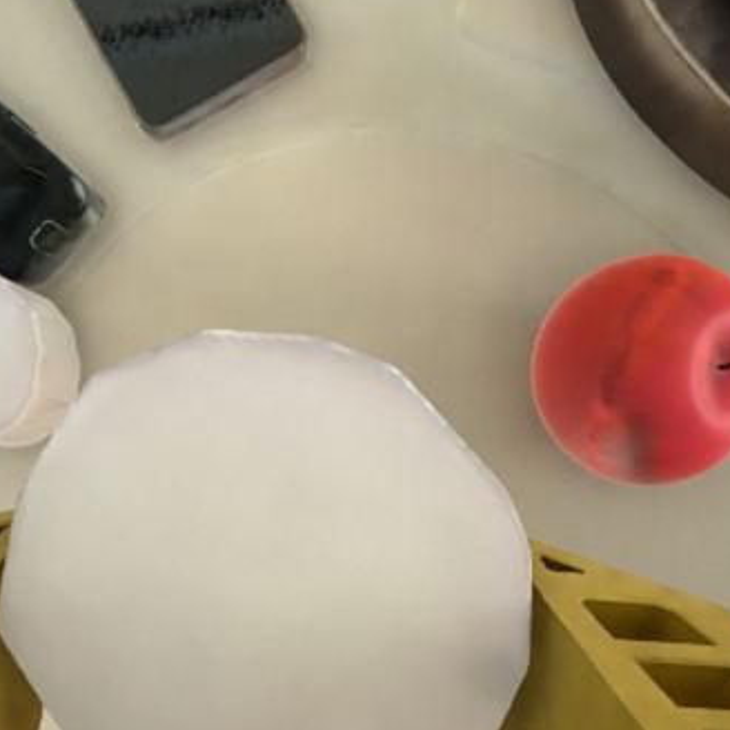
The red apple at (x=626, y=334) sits 19.2 cm from the camera.
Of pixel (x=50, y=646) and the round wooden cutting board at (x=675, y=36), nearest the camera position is pixel (x=50, y=646).
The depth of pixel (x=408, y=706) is 6.7 cm.
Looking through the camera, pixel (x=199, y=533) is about 6.6 cm away.
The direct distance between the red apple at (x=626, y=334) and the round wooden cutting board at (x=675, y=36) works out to 11.6 cm.
